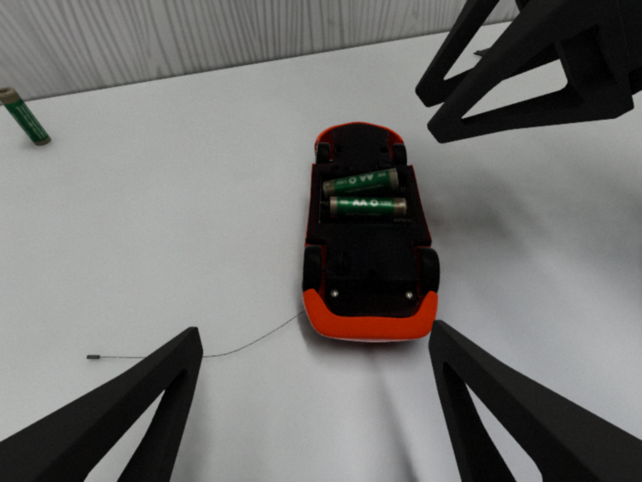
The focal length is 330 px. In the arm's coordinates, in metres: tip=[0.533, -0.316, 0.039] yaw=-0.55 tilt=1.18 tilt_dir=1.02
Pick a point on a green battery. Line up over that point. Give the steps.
Green battery: pixel (343, 208)
Spot straight below the gripper: (317, 381)
Offset right in the image ≈ 0.017 m
Offset up in the image ≈ 0.095 m
Image right, in the arm's axes = (cos(yaw), sin(yaw)) = (cos(-0.55), sin(-0.55)) = (0.853, -0.523)
Image up, in the arm's axes = (-sin(yaw), cos(yaw)) = (0.523, 0.853)
Move = offset right × image right + offset up × image up = 0.017 × (0.853, -0.523) + 0.095 × (0.523, 0.853) = (0.064, 0.072) m
New position = tip + move = (0.533, -0.316) + (0.064, 0.072) = (0.597, -0.244) m
Length of the move = √(0.064² + 0.072²) = 0.096 m
Lined up before moving (within 0.02 m)? 0.096 ≥ 0.02, so no
